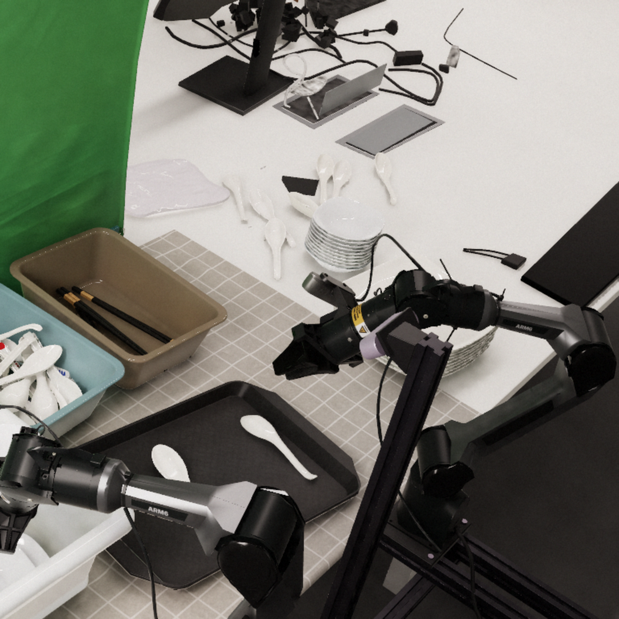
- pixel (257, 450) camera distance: 2.14 metres
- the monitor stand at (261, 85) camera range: 3.06 metres
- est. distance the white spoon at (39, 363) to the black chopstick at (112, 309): 0.24 metres
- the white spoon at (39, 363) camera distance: 2.11 metres
